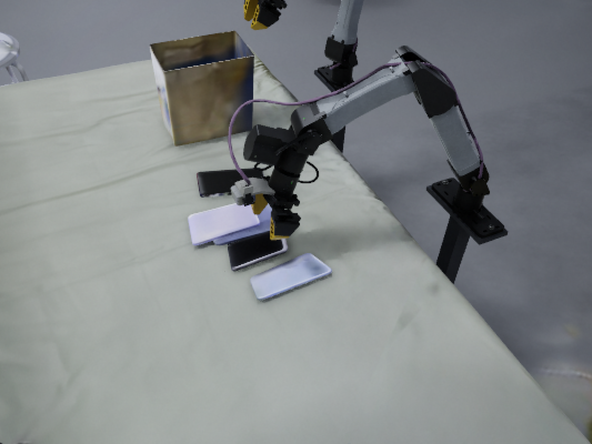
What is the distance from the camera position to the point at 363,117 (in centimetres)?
252.5

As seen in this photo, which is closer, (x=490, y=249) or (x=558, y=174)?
(x=490, y=249)

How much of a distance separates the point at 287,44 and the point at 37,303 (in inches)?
84.65

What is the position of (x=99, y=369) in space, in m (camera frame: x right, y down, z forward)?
(-0.361, 0.270, 1.070)

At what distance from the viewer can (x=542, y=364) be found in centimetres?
165.4

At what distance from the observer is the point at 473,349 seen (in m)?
1.135

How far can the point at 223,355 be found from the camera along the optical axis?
1.103 meters

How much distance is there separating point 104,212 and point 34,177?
23.7 cm

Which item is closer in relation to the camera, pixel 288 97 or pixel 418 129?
pixel 288 97

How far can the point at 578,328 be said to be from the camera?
5.747ft

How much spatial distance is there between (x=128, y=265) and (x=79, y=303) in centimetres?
13.0

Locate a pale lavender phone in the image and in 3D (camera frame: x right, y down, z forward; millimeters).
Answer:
(234,214), at (-142, -17, 1355)

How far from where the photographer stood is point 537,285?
186.5 centimetres

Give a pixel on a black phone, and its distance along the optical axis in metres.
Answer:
[242, 258], 1.270 metres

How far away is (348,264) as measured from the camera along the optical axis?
1.283m

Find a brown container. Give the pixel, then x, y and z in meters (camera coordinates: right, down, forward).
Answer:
(211,69), at (-0.209, -0.378, 1.447)

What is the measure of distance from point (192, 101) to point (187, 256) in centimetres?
43.8

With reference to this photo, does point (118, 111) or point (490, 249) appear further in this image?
point (490, 249)

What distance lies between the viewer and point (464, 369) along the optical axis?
1.101m

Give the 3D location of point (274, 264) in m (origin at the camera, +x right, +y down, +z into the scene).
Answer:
(-0.046, 0.093, 1.276)
